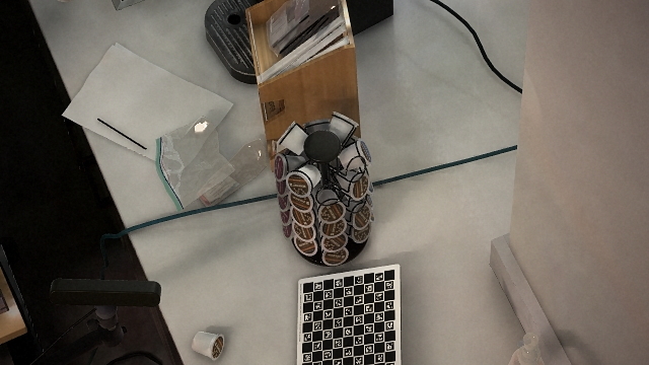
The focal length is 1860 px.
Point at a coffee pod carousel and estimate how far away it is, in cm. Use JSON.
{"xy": [314, 145], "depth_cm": 320.2}
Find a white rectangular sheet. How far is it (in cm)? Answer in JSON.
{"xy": [166, 103], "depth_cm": 364.4}
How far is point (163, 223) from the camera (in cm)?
352.5
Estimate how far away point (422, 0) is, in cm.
372.9
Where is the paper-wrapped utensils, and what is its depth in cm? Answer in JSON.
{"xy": [307, 57], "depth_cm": 328.7}
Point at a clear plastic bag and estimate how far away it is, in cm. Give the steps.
Position in the image: (177, 163)
Edges: (160, 179), (218, 149)
Apparent size = sqrt((218 - 160)^2 + (179 - 149)^2) = 65 px
True size ≈ 12.5 cm
Depth = focal length * true size / apparent size = 1860 * 12.5 / 65 = 357.7 cm
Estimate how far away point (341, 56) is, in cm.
323.3
